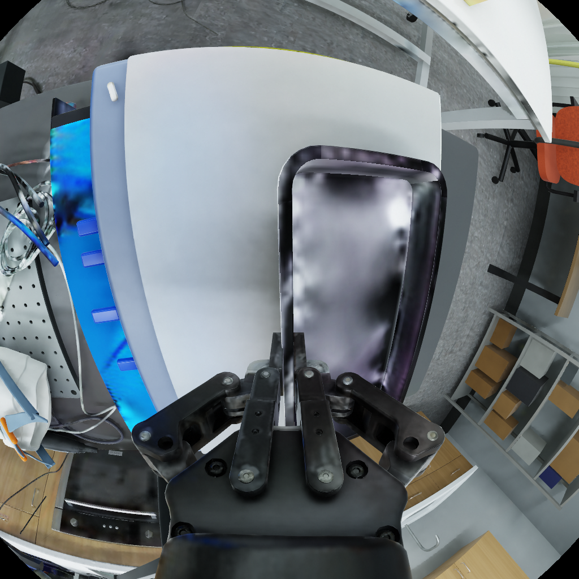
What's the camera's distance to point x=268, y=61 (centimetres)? 13.2 cm
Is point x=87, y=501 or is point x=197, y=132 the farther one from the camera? Point x=87, y=501
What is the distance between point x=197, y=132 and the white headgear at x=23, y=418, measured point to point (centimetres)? 33.2 cm
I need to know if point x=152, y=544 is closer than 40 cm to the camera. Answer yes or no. No
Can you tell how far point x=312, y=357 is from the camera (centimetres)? 19.1 cm
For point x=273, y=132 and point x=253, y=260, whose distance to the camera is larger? Point x=253, y=260
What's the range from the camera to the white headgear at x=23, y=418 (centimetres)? 15.3 cm
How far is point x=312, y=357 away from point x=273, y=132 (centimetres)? 16.4 cm
